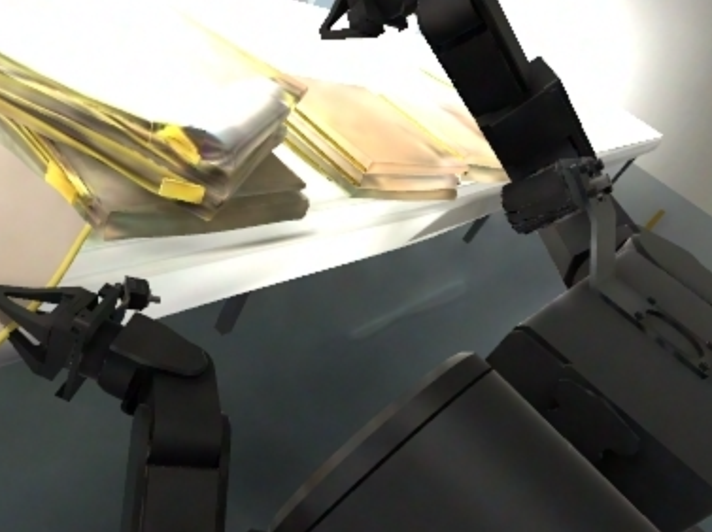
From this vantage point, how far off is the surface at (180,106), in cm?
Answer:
77 cm
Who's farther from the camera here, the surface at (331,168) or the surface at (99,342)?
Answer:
the surface at (331,168)
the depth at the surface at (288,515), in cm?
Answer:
19 cm
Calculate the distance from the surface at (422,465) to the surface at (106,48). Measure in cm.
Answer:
80 cm
